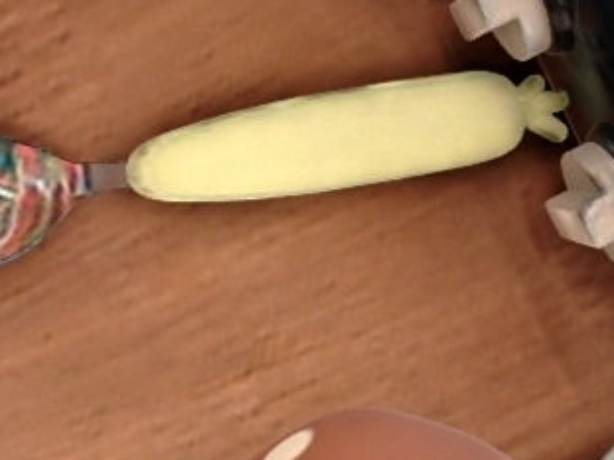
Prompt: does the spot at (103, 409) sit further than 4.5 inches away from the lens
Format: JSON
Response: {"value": true}

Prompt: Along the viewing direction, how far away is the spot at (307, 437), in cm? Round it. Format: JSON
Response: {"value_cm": 12}

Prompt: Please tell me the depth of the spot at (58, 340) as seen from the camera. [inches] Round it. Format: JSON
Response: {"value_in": 10}

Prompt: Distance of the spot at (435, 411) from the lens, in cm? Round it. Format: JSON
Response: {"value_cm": 25}

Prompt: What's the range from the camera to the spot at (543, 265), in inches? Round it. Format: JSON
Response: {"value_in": 10}

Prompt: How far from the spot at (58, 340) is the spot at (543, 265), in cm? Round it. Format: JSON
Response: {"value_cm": 11}

